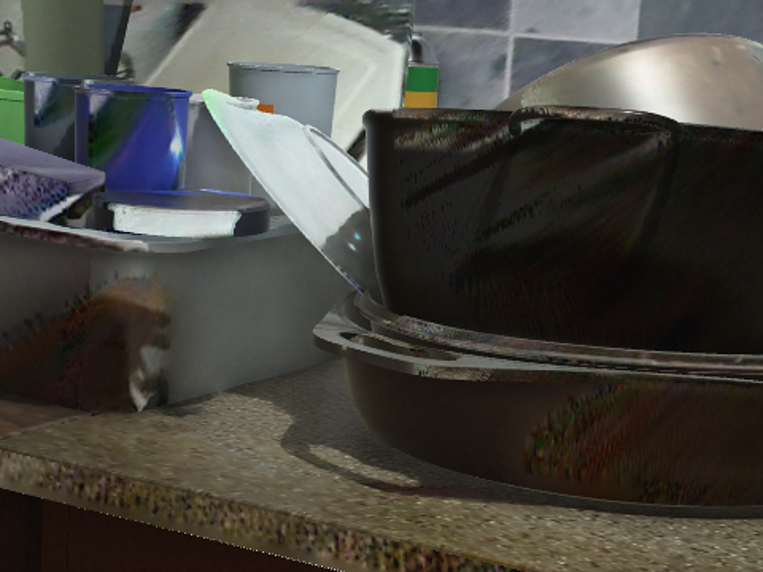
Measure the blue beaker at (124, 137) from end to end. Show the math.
Actual size ~ 6.3 cm
Opposite edges: (75, 137), (187, 137)
Apparent size = 187 - 75 = 112 px
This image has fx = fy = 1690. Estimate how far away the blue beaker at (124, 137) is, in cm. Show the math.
Distance = focal length * actual size / apparent size = 1690 * 6.3 / 112 = 95.1 cm
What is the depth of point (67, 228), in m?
0.925
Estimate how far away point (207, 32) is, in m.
1.388
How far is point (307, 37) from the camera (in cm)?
134.4
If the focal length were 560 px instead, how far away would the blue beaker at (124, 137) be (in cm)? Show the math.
Distance = focal length * actual size / apparent size = 560 * 6.3 / 112 = 31.5 cm
